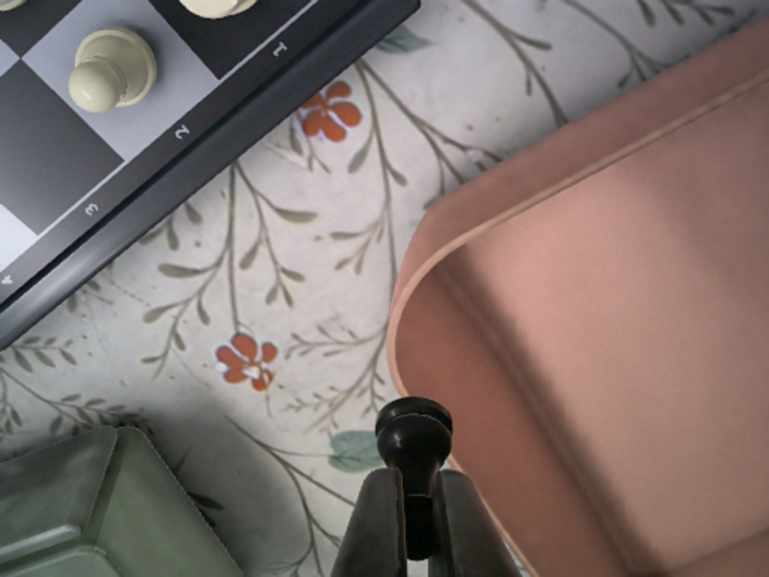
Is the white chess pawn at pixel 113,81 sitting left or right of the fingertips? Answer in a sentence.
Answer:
Aligning the TCP with the white chess pawn at pixel 113,81 requires a shift to the left.
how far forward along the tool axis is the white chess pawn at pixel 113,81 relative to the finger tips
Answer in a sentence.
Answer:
The axial distance from the jaws to the white chess pawn at pixel 113,81 is 59 millimeters.
